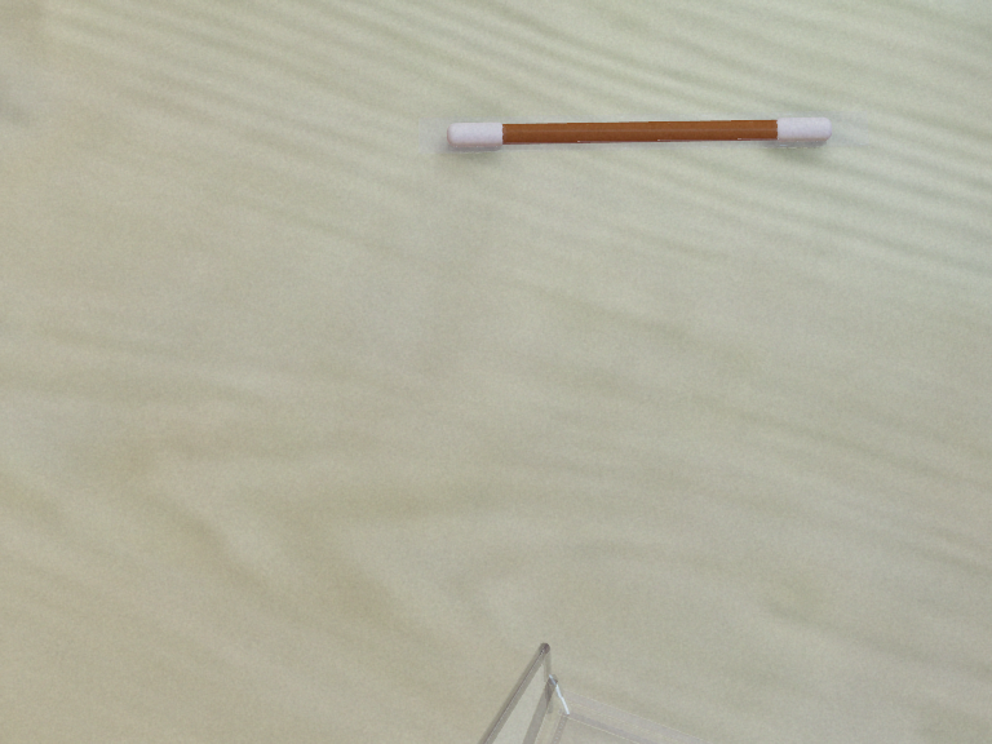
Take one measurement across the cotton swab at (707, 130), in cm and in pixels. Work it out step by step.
Actual size: about 9.8 cm
Edge pixels: (418, 135), (867, 128)
Size in pixels = sqrt((867 - 418)^2 + (135 - 128)^2) = 449 px
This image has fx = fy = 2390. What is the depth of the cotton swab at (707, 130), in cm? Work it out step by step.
Distance from the camera = focal length * actual size / size in pixels = 2390 * 9.8 / 449 = 52.2 cm
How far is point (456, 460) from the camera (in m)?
0.50
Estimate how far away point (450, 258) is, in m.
0.51
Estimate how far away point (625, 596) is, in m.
0.49
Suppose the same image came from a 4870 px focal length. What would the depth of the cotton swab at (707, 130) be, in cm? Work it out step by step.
Distance from the camera = focal length * actual size / size in pixels = 4870 * 9.8 / 449 = 106.3 cm
